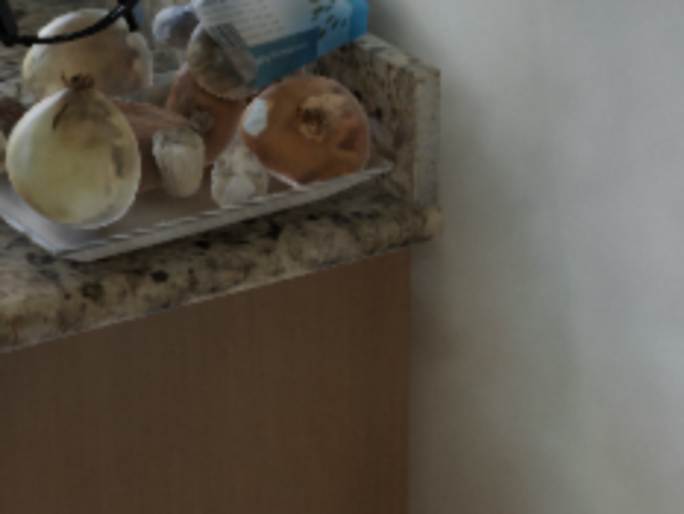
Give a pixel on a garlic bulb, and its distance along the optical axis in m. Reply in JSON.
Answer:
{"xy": [171, 154], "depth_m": 1.346}

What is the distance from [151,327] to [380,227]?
0.174 metres

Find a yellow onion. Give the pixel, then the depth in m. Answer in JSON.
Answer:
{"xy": [95, 177], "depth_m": 1.278}

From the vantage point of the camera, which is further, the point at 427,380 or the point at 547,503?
the point at 427,380

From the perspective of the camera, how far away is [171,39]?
56.74 inches

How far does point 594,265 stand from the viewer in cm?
124.6

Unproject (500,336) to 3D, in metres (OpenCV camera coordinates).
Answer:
(0.112, 0.056, 1.362)

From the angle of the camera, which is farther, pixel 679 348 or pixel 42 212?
pixel 42 212

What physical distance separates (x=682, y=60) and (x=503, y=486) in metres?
0.408

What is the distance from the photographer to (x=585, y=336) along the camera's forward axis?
1.272 m

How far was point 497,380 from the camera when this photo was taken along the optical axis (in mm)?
1378

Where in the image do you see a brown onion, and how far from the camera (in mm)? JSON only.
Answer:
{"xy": [318, 124], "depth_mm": 1338}

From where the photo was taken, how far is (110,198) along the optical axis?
1.289 meters

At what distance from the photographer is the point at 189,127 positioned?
138.3cm

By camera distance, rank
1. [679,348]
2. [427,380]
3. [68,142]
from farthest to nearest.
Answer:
[427,380]
[68,142]
[679,348]

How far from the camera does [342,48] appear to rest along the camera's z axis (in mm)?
1420

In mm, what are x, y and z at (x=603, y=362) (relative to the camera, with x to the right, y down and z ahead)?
(172, 70, 1262)

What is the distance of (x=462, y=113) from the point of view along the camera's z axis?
1.339 m

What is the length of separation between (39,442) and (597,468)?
1.241 feet

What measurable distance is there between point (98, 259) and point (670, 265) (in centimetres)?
38.7
